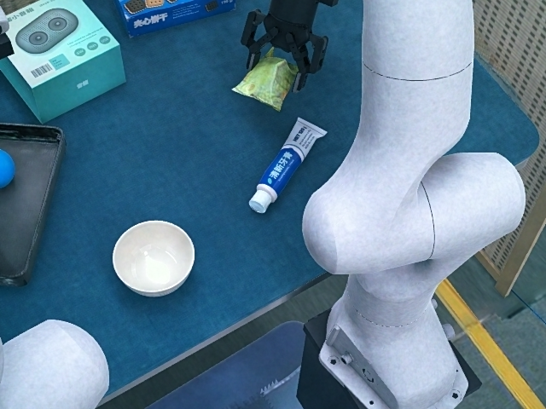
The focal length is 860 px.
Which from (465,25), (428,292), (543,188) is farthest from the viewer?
(543,188)

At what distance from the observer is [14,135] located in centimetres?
141.5

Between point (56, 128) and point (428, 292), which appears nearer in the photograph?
point (428, 292)

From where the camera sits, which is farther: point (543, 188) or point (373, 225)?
point (543, 188)

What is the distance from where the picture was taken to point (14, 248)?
1315mm

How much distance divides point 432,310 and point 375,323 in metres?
0.099

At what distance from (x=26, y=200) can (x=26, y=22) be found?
310 mm

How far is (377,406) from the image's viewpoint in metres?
1.181

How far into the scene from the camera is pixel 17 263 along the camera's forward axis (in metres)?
1.301

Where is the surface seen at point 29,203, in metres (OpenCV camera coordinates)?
(-0.386, -0.002, 1.359)

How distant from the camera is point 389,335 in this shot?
1.115m

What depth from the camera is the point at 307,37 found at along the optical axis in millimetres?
1371

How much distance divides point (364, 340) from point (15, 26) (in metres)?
0.786

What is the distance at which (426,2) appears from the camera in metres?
0.775

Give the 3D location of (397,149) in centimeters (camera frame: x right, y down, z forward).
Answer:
(12.4, -5.5, 86.0)

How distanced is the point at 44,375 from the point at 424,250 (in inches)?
16.30

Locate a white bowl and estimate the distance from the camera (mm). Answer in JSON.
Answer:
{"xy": [147, 252], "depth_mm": 1309}

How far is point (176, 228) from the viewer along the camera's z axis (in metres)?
1.281
